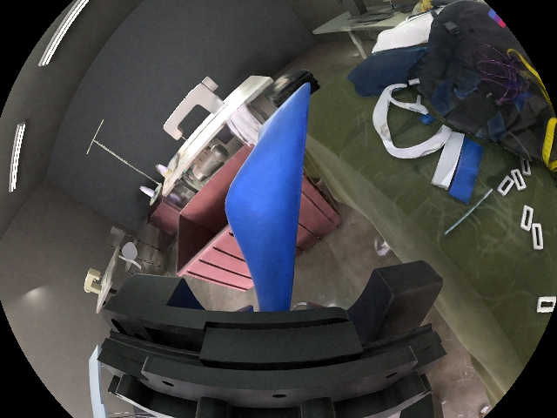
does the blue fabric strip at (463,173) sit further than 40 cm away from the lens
No

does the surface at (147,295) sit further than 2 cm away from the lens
Yes

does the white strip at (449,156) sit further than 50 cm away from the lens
No

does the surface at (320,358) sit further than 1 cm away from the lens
Yes

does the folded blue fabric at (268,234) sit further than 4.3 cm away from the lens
Yes

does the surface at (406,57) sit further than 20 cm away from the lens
Yes

